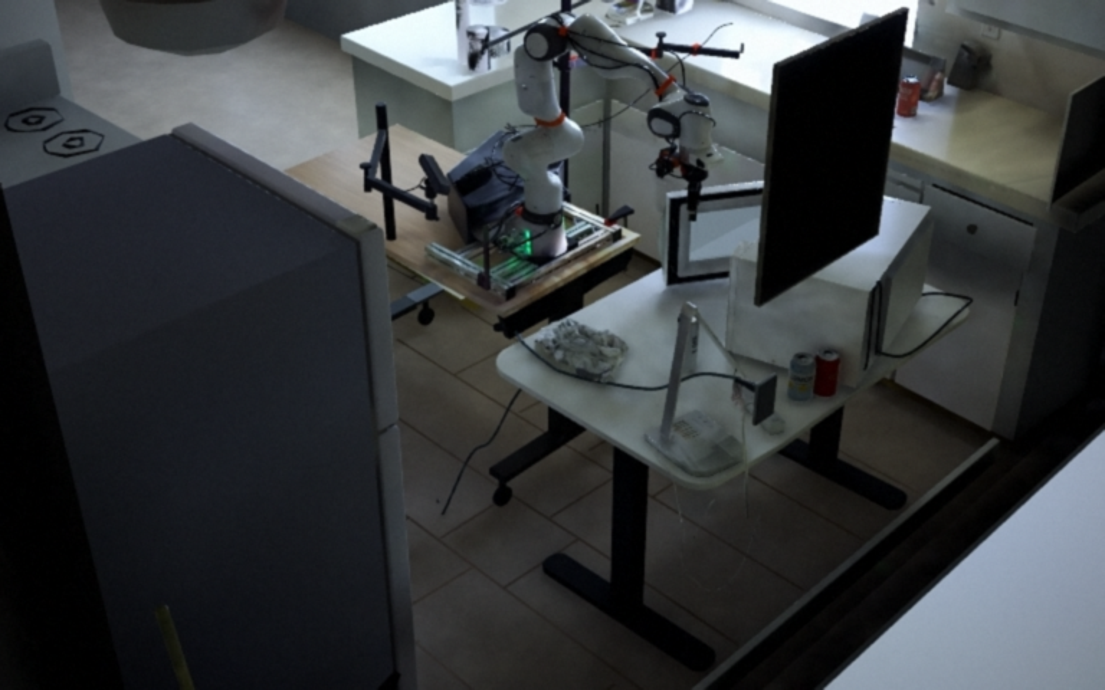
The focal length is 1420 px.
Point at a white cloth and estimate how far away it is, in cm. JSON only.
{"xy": [584, 341], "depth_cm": 381.0}
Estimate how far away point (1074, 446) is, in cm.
475.5
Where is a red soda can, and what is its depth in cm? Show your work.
Location: (910, 94)
Edges: (905, 117), (911, 76)
Apparent size = √((911 − 905)² + (117 − 76)²) = 41 px
Actual size ≈ 13.4 cm
Distance from the camera = focal length × actual size ÷ apparent size = 1420 × 13.4 ÷ 41 = 464.1 cm
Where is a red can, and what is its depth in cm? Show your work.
Location: (823, 365)
Edges: (825, 398), (828, 348)
Apparent size = √((828 − 825)² + (398 − 348)²) = 50 px
Actual size ≈ 13.1 cm
Distance from the camera = focal length × actual size ÷ apparent size = 1420 × 13.1 ÷ 50 = 372.0 cm
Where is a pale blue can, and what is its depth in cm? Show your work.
Location: (805, 383)
Edges: (798, 402), (804, 352)
Apparent size = √((804 − 798)² + (402 − 352)²) = 50 px
Actual size ≈ 13.1 cm
Distance from the camera = focal length × actual size ÷ apparent size = 1420 × 13.1 ÷ 50 = 372.0 cm
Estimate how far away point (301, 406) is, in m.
2.900
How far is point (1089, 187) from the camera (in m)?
4.242
